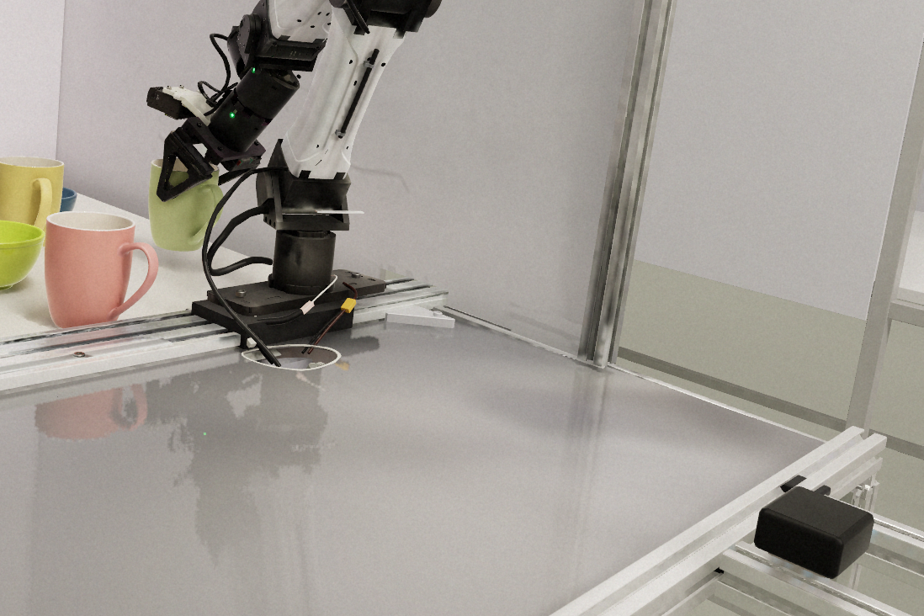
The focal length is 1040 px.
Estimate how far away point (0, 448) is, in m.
0.724
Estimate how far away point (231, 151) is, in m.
1.209
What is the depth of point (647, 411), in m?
0.949
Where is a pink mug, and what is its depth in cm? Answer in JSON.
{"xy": [86, 286], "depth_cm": 96.7}
